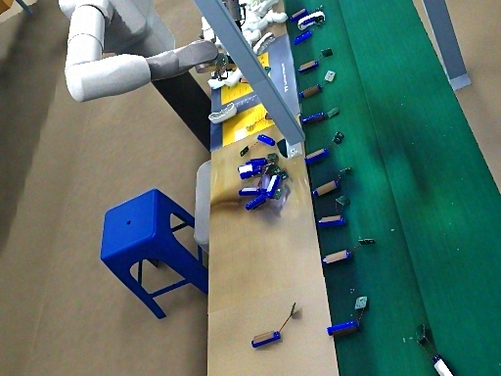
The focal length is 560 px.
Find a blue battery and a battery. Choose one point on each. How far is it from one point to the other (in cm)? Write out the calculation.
Blue battery: at (317, 155), depth ≈ 154.8 cm
Battery: at (329, 186), depth ≈ 146.5 cm
Gap across the image ≈ 8.9 cm
Depth gap = 154.8 − 146.5 = 8.3 cm
Straight-line distance = √(gap across the image² + depth gap²) = √(8.9² + 8.3²) = 12.2 cm
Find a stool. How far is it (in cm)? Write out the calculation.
Position in the image: (137, 215)
Opposite edges: (128, 200), (173, 288)
Size in the image = √((173 − 128)² + (288 − 200)²) = 99 px
True size ≈ 41.9 cm
Distance from the camera = focal length × true size ÷ size in the image = 560 × 41.9 ÷ 99 = 237.0 cm
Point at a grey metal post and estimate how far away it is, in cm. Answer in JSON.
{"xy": [250, 70], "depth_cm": 144.5}
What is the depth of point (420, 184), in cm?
135.1
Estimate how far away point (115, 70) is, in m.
1.348
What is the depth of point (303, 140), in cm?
163.1
